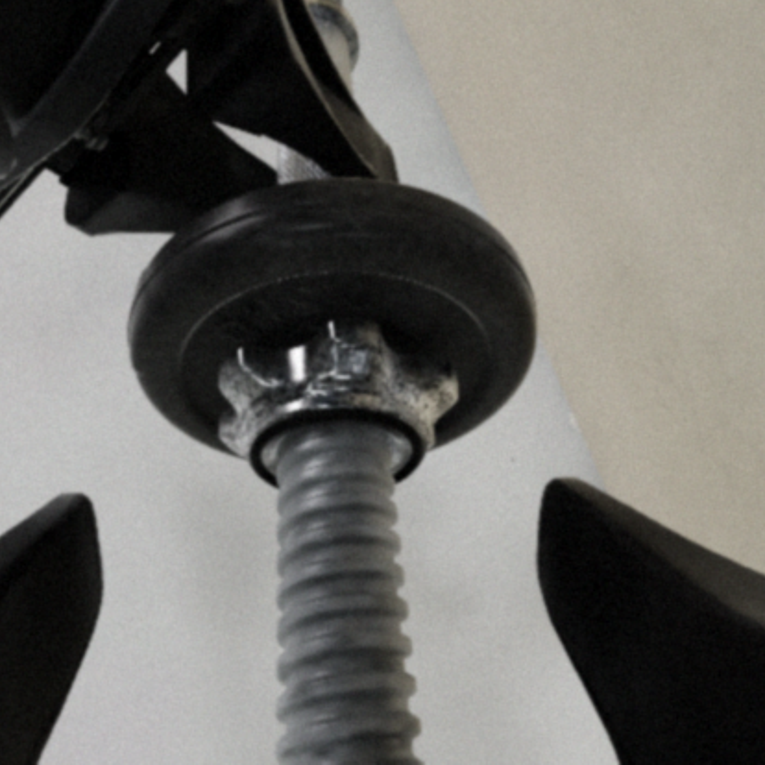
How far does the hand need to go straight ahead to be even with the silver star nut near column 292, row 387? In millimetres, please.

Approx. 19 mm.

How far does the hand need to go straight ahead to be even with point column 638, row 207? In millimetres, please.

Approx. 318 mm.

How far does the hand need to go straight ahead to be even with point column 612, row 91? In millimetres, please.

Approx. 323 mm.

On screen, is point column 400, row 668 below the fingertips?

Yes.

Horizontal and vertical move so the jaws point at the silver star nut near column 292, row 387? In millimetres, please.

Move 5 mm left and 22 mm up to align with the silver star nut near column 292, row 387.

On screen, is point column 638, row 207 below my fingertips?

No.

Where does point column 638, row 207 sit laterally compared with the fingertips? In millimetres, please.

205 mm right or so.

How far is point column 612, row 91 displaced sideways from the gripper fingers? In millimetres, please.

About 182 mm right, I think.

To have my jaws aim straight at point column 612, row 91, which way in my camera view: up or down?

Head up to aim at point column 612, row 91.

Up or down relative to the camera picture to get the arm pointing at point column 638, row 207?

Up from the camera's view.

